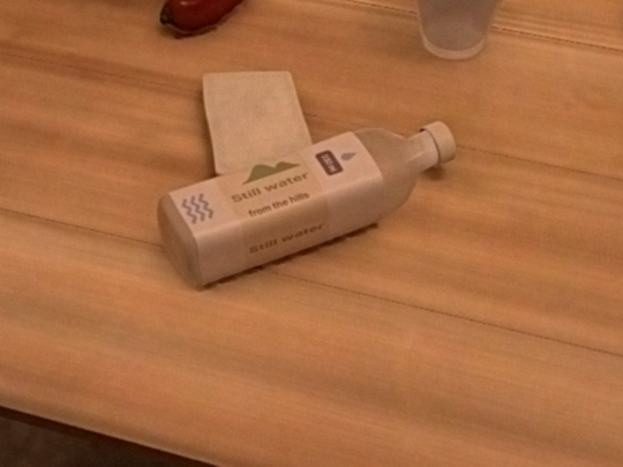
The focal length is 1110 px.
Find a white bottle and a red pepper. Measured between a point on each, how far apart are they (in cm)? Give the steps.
White bottle: pixel (358, 197), depth ≈ 73.5 cm
Red pepper: pixel (195, 1), depth ≈ 92.3 cm
Offset across the image ≈ 20.5 cm
Depth offset = 92.3 - 73.5 = 18.8 cm
Total distance = sqrt(offset across the image^2 + depth offset^2) = sqrt(20.5^2 + 18.8^2) = 27.8 cm
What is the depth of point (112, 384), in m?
0.684
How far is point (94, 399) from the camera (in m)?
0.676
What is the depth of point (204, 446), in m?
0.650
